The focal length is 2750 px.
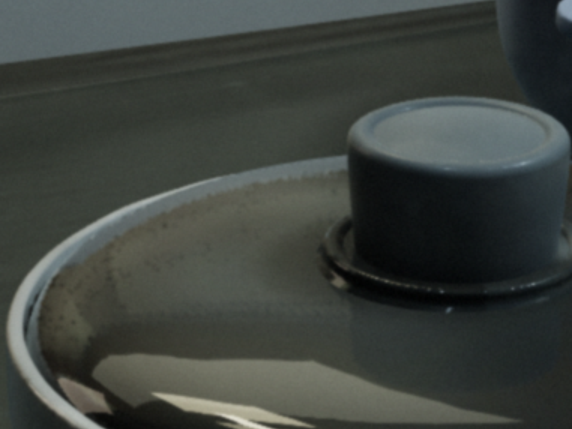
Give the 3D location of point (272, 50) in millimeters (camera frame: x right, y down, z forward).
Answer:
(-3, -38, 633)

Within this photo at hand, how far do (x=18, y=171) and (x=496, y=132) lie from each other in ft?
0.764

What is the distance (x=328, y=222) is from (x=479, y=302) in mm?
34

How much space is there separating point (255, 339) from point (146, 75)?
29.3 centimetres

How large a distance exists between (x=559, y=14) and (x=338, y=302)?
0.160 m

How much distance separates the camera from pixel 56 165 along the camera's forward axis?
0.559m

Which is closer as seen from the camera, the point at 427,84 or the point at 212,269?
the point at 212,269

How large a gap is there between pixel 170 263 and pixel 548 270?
0.048 m

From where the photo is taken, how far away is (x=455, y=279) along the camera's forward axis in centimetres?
33.3

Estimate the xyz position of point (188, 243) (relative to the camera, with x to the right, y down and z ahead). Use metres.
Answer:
(-0.012, 0.004, 0.352)

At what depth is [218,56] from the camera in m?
0.629

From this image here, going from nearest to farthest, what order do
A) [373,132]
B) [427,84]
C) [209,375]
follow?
[209,375] < [373,132] < [427,84]

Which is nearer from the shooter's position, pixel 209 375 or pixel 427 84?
pixel 209 375

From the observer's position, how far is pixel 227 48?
2.081 ft

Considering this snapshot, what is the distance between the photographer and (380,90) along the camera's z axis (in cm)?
60.4

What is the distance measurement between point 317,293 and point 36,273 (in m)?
0.042

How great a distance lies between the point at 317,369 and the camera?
1.037ft

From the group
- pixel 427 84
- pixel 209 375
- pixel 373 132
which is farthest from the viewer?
pixel 427 84

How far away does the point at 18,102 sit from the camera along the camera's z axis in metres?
0.595

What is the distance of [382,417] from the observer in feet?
1.004

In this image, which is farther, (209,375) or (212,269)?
(212,269)

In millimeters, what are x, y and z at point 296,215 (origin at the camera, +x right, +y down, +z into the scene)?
(1, 0, 360)

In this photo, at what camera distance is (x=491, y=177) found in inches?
12.88
